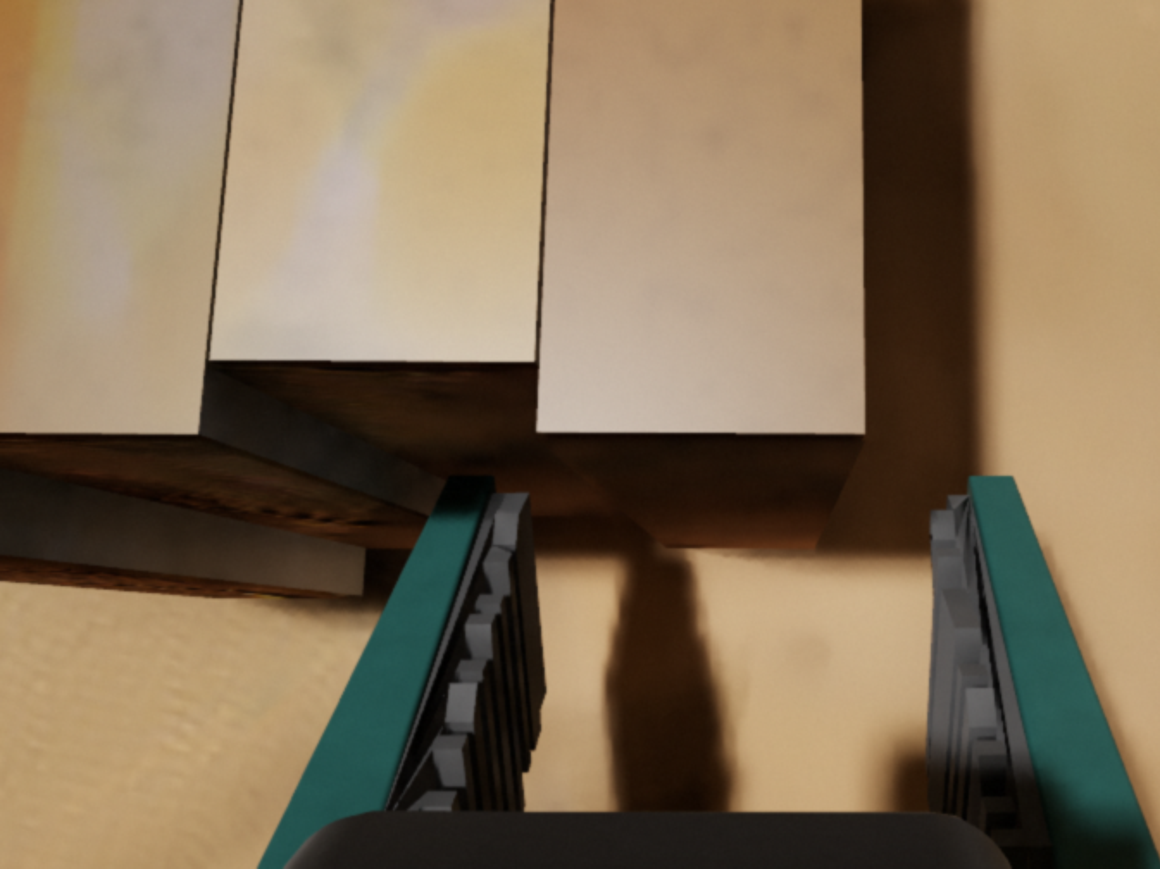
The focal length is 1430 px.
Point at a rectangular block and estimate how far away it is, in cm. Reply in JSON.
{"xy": [657, 64], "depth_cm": 8.7}
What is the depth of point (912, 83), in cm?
19.8
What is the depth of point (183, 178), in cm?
8.5
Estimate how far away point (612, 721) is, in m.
0.18
